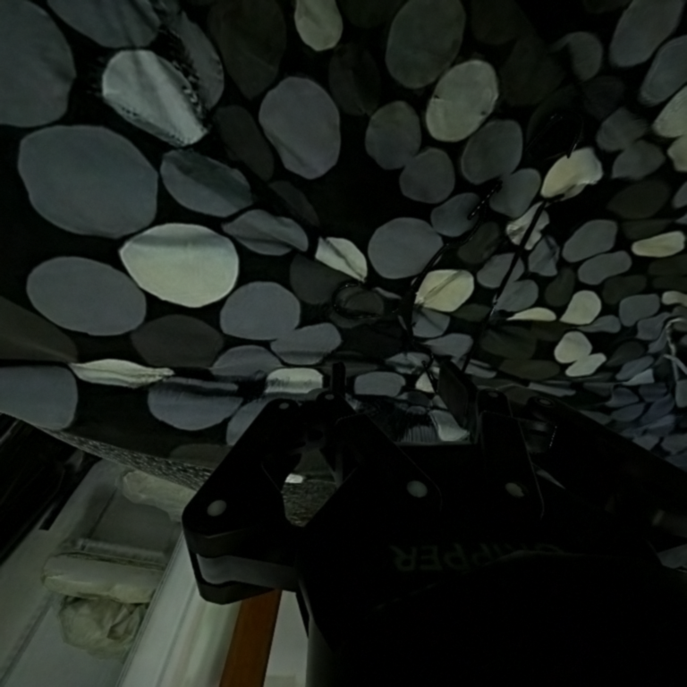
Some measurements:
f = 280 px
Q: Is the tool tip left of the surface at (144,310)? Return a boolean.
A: false
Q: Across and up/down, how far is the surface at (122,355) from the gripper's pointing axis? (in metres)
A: 0.296 metres left, 0.055 metres down
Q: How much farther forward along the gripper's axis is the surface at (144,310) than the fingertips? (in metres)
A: roughly 0.154 metres
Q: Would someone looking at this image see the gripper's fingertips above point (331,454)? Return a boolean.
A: true
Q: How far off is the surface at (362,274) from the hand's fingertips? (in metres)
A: roughly 0.227 metres
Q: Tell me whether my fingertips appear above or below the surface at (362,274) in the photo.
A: below
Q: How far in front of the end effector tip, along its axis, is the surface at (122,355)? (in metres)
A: roughly 0.174 metres
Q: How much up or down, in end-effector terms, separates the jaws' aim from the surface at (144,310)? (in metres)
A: 0.005 metres up
